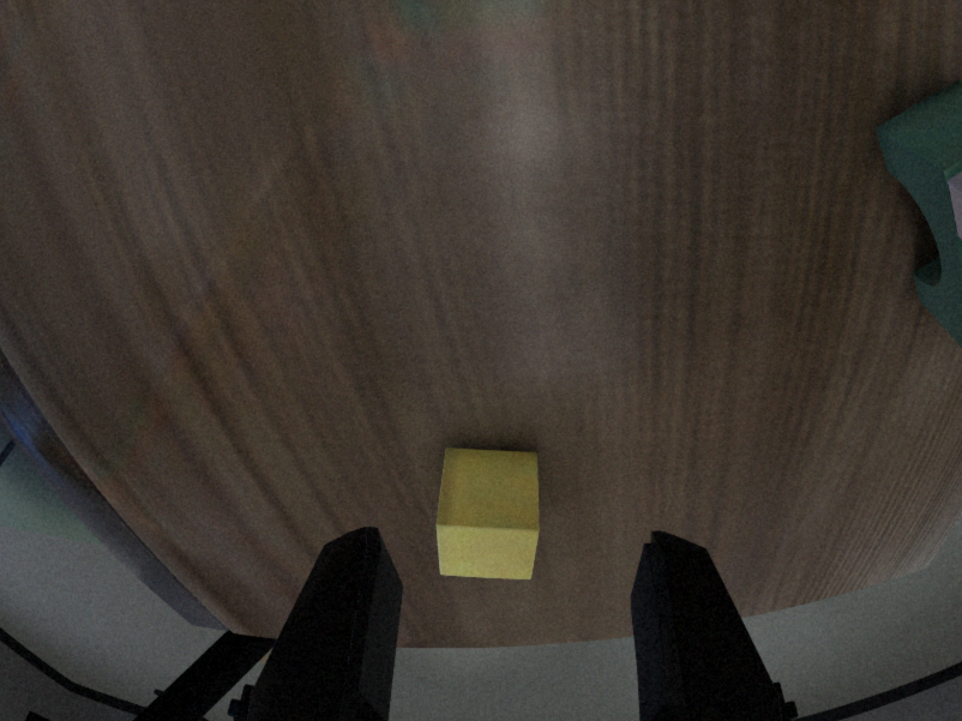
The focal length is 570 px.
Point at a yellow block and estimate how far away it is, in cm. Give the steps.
Position in the image: (503, 504)
Opposite edges: (438, 511), (538, 516)
Span in the image = sqrt((538 - 438)**2 + (516 - 511)**2) = 100 px
Physical span ~ 2.8 cm
Distance from the camera = focal length * physical span / span in the image = 570 * 2.8 / 100 = 16.0 cm
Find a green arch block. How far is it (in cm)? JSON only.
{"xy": [920, 138], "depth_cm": 10.5}
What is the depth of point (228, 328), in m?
0.15
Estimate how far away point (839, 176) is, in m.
0.13
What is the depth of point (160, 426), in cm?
17.6
